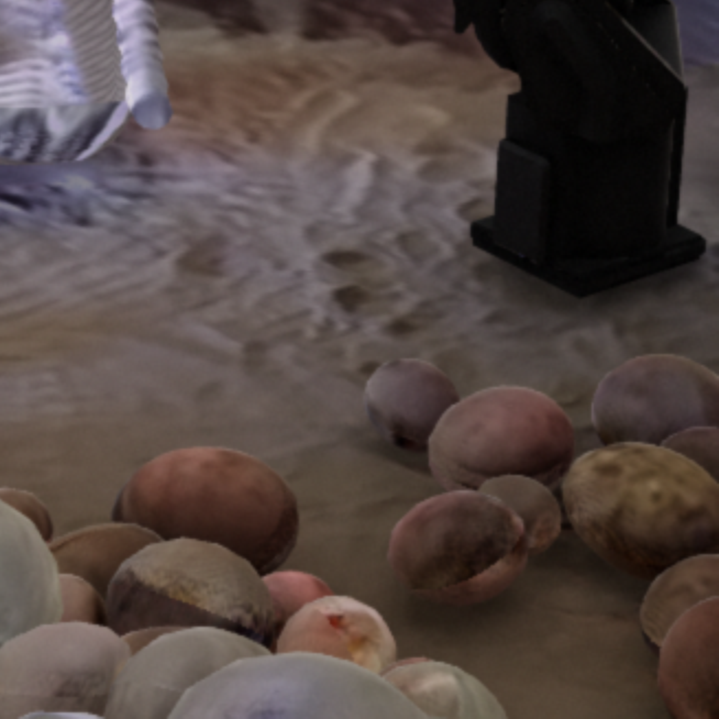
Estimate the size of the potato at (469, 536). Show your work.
Actual size ≈ 4.0 cm
Edge pixels: (413, 593), (503, 503)
Size in pixels = √((503 - 413)² + (593 - 503)²) = 127 px
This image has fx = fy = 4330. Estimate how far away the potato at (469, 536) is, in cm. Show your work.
Distance = focal length × actual size / size in pixels = 4330 × 4.0 / 127 = 136.4 cm
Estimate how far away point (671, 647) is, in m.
1.288
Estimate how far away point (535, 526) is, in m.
1.386
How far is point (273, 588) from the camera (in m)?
1.323
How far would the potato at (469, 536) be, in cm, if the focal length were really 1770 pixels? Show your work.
Distance = focal length × actual size / size in pixels = 1770 × 4.0 / 127 = 55.7 cm
